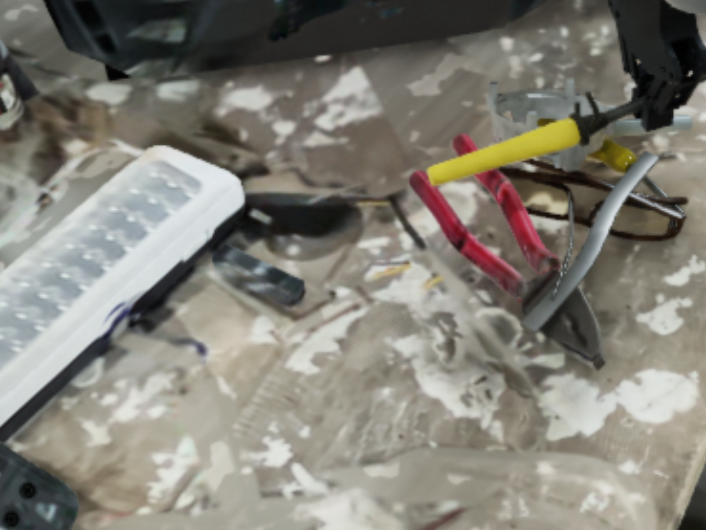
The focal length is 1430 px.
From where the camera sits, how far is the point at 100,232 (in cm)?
95.0

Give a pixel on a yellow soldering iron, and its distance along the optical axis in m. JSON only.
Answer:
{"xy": [473, 165], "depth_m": 0.863}

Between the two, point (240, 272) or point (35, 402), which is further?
point (240, 272)

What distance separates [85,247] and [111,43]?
19.5 cm

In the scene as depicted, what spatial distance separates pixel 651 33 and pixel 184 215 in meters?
0.328

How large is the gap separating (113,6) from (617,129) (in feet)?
1.217

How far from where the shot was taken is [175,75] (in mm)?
1098

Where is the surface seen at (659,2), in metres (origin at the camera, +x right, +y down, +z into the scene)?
(0.174, -0.149, 0.806)

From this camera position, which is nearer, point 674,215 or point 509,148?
point 509,148

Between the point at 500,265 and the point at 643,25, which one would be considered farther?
the point at 500,265

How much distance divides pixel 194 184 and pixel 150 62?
0.150m

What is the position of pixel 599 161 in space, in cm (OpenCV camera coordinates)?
(17.3, -7.2, 99.4)

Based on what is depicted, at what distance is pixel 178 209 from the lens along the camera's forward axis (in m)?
0.959

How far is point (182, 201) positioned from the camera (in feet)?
3.164

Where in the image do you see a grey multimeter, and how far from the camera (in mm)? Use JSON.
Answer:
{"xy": [4, 511], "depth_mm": 783}

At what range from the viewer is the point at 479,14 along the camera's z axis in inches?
43.15

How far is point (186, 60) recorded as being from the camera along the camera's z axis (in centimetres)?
109.4

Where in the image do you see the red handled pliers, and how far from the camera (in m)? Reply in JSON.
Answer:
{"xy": [515, 287], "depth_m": 0.904}

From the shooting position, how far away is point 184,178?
98.1 centimetres

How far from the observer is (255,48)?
1.099 metres

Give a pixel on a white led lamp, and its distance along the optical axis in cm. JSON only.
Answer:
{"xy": [87, 305], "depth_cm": 90.3}

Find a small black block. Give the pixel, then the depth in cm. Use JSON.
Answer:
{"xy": [259, 276], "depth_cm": 93.5}
